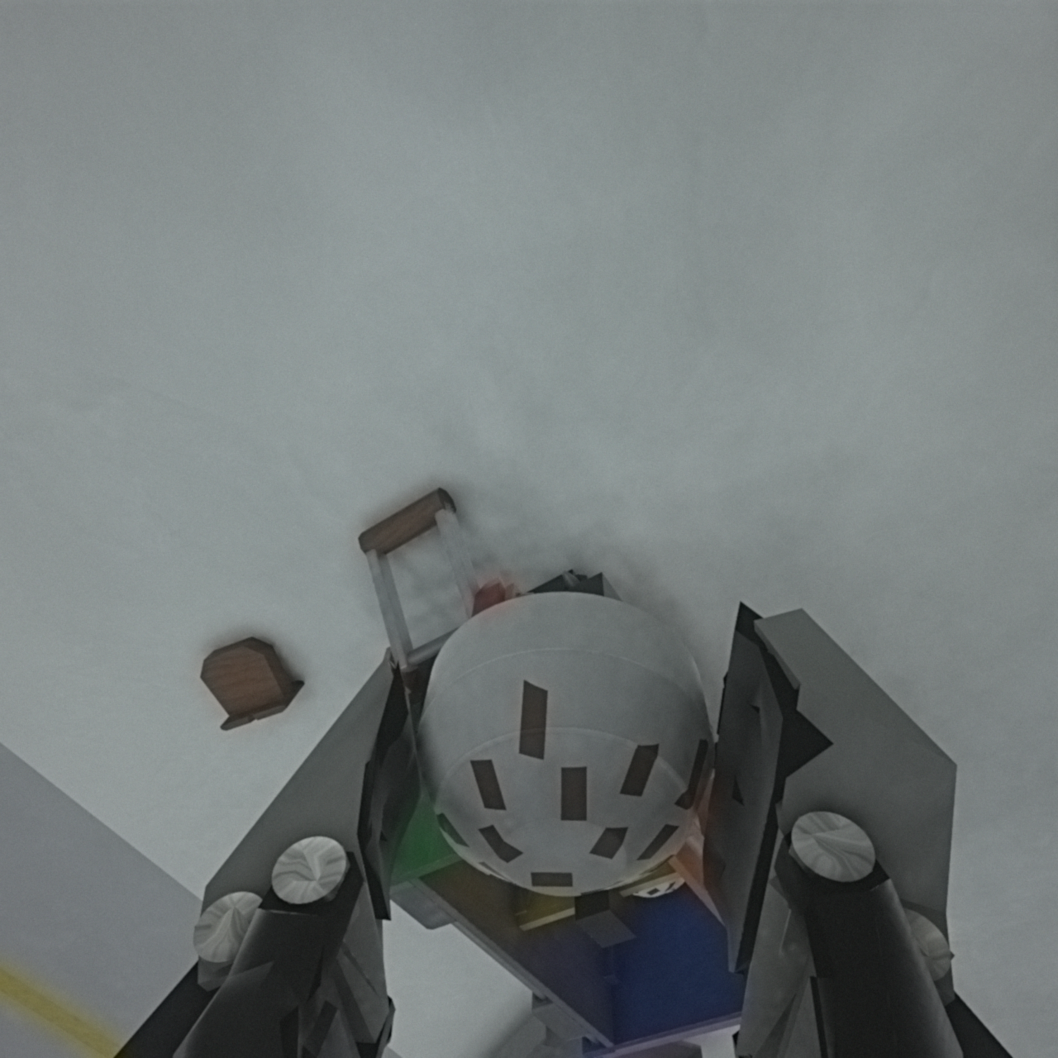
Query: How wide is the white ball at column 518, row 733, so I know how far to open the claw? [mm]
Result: 44 millimeters.
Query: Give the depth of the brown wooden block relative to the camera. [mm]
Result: 355 millimeters.
